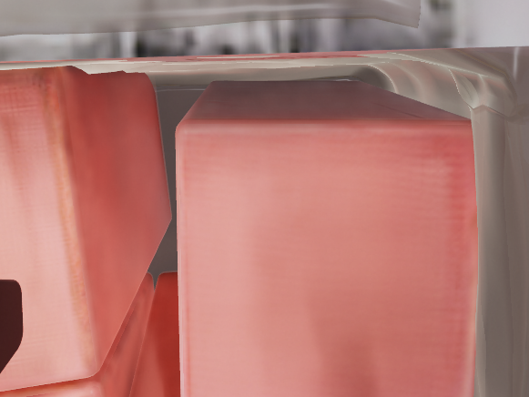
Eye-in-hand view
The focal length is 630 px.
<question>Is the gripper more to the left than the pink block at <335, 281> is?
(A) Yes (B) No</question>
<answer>A</answer>
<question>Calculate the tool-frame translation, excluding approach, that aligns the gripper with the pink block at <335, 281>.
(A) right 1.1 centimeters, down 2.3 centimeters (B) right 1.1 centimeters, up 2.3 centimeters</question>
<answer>A</answer>
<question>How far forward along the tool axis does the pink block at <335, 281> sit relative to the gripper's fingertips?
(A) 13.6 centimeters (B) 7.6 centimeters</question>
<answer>B</answer>
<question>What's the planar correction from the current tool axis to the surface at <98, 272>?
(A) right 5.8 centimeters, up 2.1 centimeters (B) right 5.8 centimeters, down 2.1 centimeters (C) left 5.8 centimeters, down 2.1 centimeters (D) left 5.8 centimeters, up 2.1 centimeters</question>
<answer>C</answer>
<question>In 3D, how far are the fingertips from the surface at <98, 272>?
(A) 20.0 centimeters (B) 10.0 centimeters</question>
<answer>B</answer>
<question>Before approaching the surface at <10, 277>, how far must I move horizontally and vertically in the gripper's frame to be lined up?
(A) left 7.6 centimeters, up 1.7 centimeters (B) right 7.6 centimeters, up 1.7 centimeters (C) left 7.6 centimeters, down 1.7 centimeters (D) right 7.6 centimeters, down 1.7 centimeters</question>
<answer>C</answer>
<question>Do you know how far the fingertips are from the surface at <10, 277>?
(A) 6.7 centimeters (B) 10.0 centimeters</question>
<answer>B</answer>
